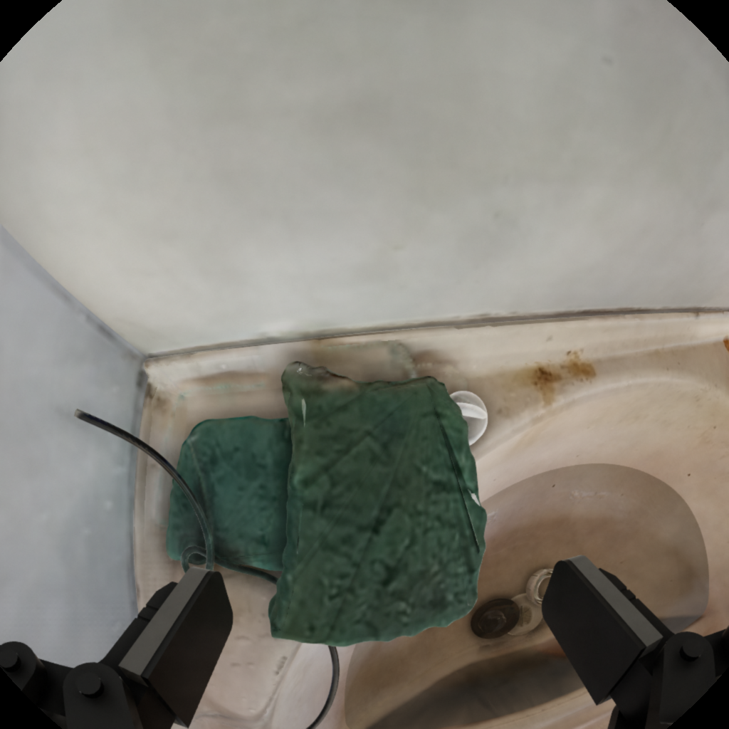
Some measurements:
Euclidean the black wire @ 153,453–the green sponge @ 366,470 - 8.1 cm
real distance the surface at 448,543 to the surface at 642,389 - 17.4 cm
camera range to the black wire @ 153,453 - 10.2 cm
